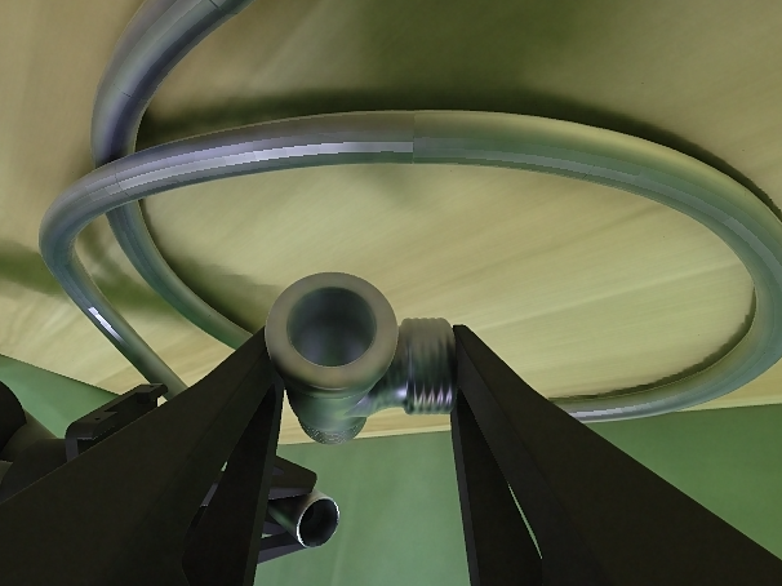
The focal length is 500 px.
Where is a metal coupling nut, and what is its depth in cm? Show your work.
Location: (312, 532)
Edges: (288, 531), (323, 493)
Span in the image = sqrt((323 - 288)^2 + (531 - 493)^2) = 52 px
True span: about 2.3 cm
Depth = focal length * true span / span in the image = 500 * 2.3 / 52 = 22.1 cm
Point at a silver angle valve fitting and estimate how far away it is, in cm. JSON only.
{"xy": [340, 382], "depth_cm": 9.1}
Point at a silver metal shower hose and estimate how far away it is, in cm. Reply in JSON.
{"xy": [600, 159], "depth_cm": 13.6}
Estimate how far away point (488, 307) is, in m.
0.253
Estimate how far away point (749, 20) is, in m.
0.115
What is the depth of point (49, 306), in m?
0.380
